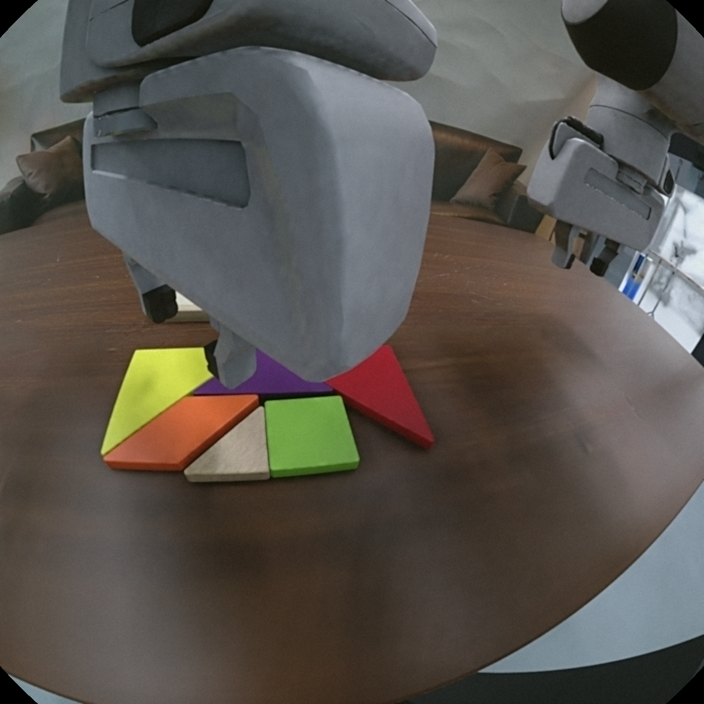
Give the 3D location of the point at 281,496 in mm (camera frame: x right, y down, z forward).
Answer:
(-36, 75, 154)

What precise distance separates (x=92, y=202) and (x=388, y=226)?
0.176m

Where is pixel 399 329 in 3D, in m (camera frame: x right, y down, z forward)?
(0.043, -0.020, 0.289)

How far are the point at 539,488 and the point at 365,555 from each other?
0.122m

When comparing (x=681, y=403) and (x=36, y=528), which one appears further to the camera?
(x=681, y=403)

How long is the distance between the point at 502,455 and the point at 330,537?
0.124 m

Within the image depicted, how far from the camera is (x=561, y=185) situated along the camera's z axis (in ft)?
0.629

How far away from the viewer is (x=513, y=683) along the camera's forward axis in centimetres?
23.2

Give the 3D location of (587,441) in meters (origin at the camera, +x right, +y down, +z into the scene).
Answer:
(0.191, 0.073, 0.210)

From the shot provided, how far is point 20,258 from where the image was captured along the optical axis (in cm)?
31.4

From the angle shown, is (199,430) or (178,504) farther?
(199,430)

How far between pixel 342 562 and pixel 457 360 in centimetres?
18.8

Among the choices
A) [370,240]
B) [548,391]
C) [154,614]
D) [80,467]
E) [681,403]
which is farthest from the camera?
[681,403]

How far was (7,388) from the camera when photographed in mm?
154

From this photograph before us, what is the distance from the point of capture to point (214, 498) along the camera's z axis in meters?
0.145

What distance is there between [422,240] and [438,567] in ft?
0.486

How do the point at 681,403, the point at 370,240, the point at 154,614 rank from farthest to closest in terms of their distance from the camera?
the point at 681,403 → the point at 154,614 → the point at 370,240

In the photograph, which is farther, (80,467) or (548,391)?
(548,391)

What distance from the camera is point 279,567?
0.409 feet

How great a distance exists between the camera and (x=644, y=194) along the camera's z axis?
20.2 centimetres

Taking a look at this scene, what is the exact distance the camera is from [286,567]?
12.5cm

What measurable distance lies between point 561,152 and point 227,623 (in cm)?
36.0

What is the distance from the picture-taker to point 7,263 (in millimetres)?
300
